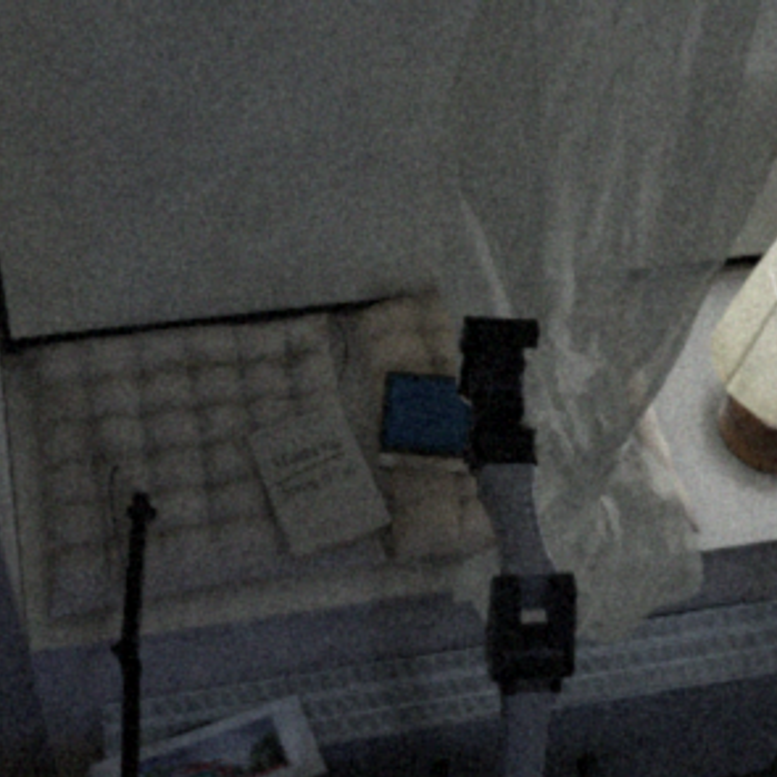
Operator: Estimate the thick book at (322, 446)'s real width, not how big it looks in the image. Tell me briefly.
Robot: About 0.14 meters across.
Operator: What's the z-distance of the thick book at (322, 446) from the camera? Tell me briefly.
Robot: 2.34 meters.
